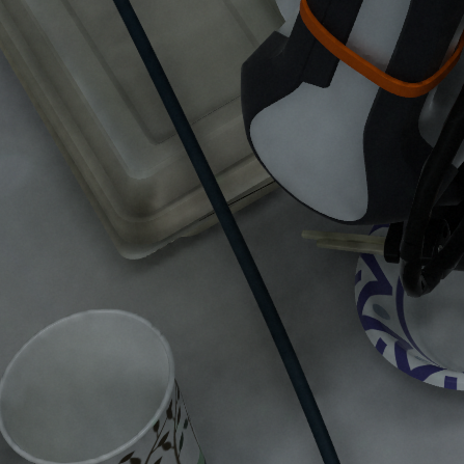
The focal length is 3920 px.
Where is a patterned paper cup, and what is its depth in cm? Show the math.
Position in the image: (76, 425)
Edges: (13, 449), (182, 396)
Span in the image = √((182 − 13)² + (449 − 396)²) = 177 px
True span ≈ 8.5 cm
Depth = focal length × true span ÷ span in the image = 3920 × 8.5 ÷ 177 = 188.2 cm
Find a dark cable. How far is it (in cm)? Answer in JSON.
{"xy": [123, 5], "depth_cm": 198.1}
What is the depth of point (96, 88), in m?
2.04
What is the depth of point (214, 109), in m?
2.01
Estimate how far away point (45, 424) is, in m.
1.92
